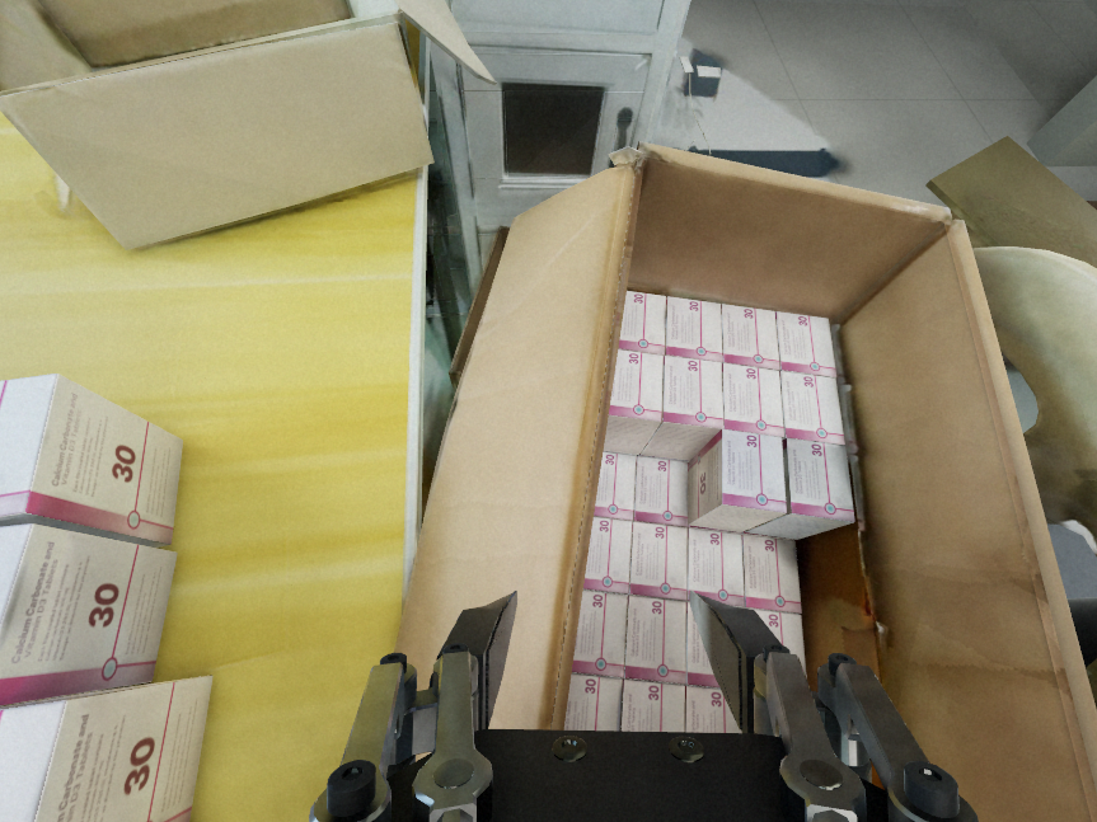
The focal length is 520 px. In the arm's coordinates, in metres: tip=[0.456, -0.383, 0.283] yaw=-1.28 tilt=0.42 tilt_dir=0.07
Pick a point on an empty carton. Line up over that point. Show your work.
Empty carton: at (191, 61)
Where the gripper would land: (560, 610)
Error right in the image ≈ -0.245 m
Error up in the image ≈ 0.299 m
Image right, in the arm's axes = (cos(yaw), sin(yaw)) = (cos(-1.28), sin(-1.28)) = (0.287, -0.958)
Image up, in the arm's axes = (-sin(yaw), cos(yaw)) = (0.958, 0.287)
Move = error right × image right + error up × image up = -0.245 × (0.287, -0.958) + 0.299 × (0.958, 0.287) = (0.216, 0.321) m
Target = tip + move = (0.456, -0.383) + (0.216, 0.321) = (0.672, -0.062) m
Length of the move = √(0.216² + 0.321²) = 0.387 m
Lined up before moving (within 0.02 m)? 0.387 ≥ 0.02, so no
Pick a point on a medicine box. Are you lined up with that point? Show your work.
Medicine box: at (816, 498)
Where the gripper would land: (560, 610)
Error right in the image ≈ 0.194 m
Error up in the image ≈ 0.078 m
Image right, in the arm's axes = (cos(yaw), sin(yaw)) = (cos(-1.28), sin(-1.28)) = (0.287, -0.958)
Image up, in the arm's axes = (-sin(yaw), cos(yaw)) = (0.958, 0.287)
Move = error right × image right + error up × image up = 0.194 × (0.287, -0.958) + 0.078 × (0.958, 0.287) = (0.130, -0.163) m
Target = tip + move = (0.456, -0.383) + (0.130, -0.163) = (0.586, -0.546) m
Length of the move = √(0.130² + (-0.163)²) = 0.208 m
Lined up (within 0.02 m)? 0.208 ≥ 0.02, so no
